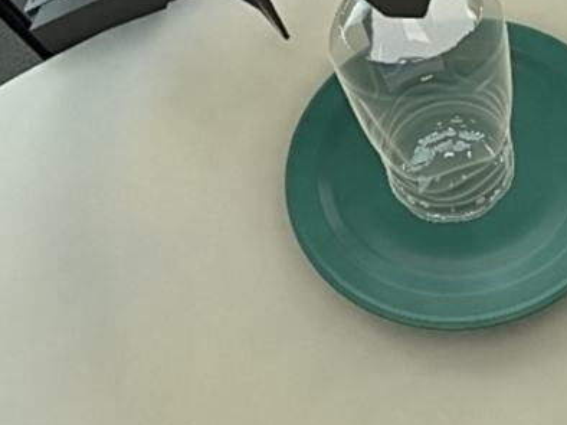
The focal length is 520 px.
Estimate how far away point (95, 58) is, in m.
0.41
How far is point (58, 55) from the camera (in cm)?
43.6
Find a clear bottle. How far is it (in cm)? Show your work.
Location: (438, 154)
Edges: (360, 122), (510, 68)
Size in the image = sqrt((510 - 360)^2 + (122 - 68)^2) = 159 px
Physical size ≈ 5.5 cm
Depth = focal length * physical size / size in the image = 520 * 5.5 / 159 = 18.0 cm
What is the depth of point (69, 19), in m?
0.41
